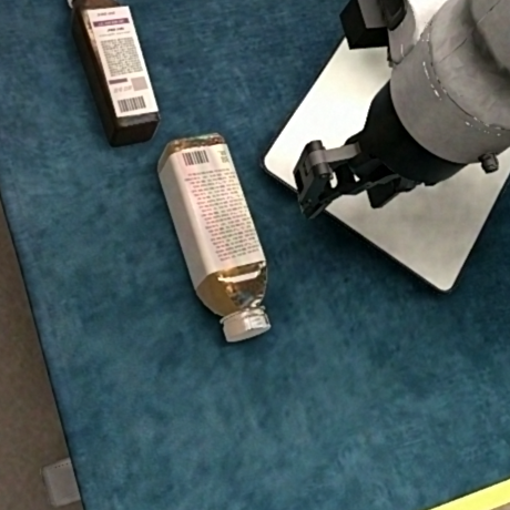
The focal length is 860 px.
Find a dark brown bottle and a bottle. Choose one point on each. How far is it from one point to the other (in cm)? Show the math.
Dark brown bottle: pixel (128, 114), depth ≈ 76.4 cm
Bottle: pixel (215, 257), depth ≈ 73.5 cm
Difference across the image ≈ 15.0 cm
Depth difference = 76.4 - 73.5 = 2.9 cm
Straight-line distance = √(difference across the image² + depth difference²) = √(15.0² + 2.9²) = 15.3 cm
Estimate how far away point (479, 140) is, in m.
0.487
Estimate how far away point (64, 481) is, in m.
1.388
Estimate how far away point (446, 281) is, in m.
0.830
